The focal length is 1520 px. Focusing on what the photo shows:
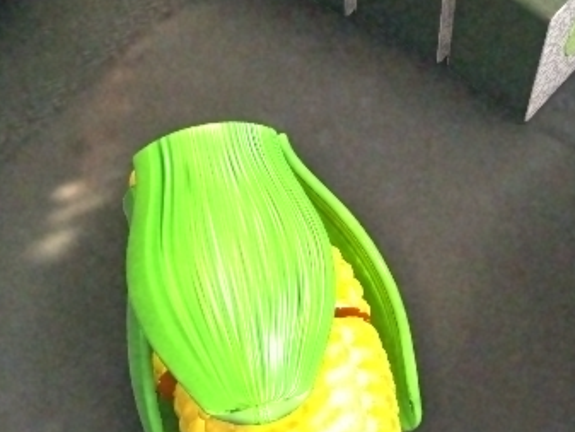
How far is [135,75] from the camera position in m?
0.313

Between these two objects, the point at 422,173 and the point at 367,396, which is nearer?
the point at 367,396

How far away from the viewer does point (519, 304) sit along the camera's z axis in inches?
11.30

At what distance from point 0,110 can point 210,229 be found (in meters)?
0.083

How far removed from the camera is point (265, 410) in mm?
228

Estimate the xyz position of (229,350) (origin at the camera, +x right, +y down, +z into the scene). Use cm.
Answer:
(-0.9, 2.1, 23.4)

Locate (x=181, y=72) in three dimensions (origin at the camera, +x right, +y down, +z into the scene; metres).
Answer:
(-0.022, -0.029, 0.313)

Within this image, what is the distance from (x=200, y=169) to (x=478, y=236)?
6.7 centimetres

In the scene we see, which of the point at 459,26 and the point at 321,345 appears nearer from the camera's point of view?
the point at 321,345

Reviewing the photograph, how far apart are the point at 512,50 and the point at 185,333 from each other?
9.3 cm

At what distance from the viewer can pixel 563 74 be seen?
306 millimetres

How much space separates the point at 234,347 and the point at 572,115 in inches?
4.19

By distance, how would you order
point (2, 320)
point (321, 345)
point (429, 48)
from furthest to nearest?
point (429, 48)
point (2, 320)
point (321, 345)

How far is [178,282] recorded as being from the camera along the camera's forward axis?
24.1cm

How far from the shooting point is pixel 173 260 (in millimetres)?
244

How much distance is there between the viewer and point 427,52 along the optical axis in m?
0.310

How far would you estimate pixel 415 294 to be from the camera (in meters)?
0.289
